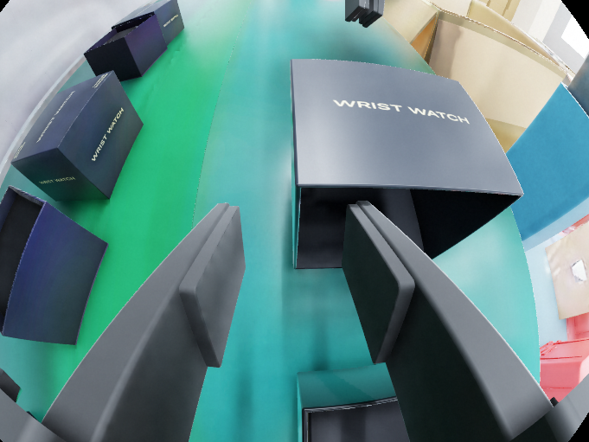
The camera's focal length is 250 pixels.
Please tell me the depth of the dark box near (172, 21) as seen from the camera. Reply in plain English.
Relative to the camera, the dark box near (172, 21) sits at a depth of 29.2 centimeters.
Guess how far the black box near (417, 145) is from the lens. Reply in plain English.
The black box near (417, 145) appears at a camera distance of 7.3 centimeters.
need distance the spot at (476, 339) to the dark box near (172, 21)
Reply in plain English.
A string stretched from the spot at (476, 339) to the dark box near (172, 21) would measure 51.2 centimeters.
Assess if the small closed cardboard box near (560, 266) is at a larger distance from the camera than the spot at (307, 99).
yes
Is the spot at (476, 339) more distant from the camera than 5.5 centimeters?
no
